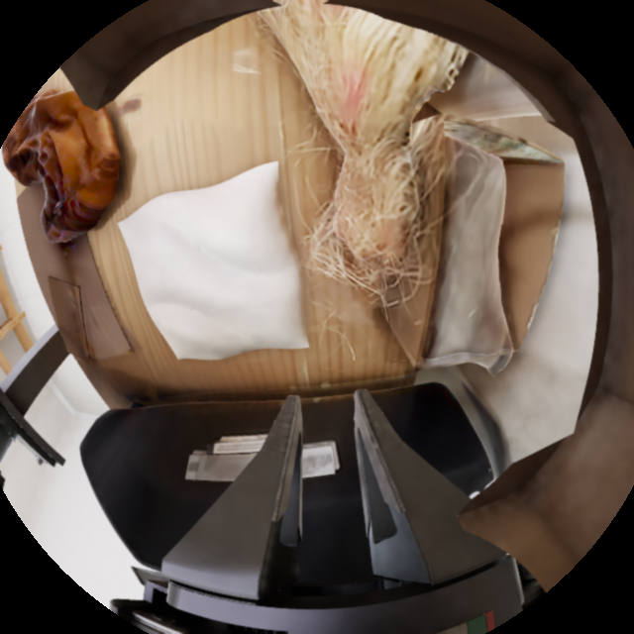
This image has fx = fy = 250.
> How distant is the white cloth located at [185, 270] from the brown rag located at [81, 166]? Round it.
about 0.12 metres
> Say whether the white cloth located at [185, 270] sits closer to the lens than the point at [299, 510] does. True or false?
false
> The brown rag located at [81, 166] — depth? Round it.
about 0.09 metres
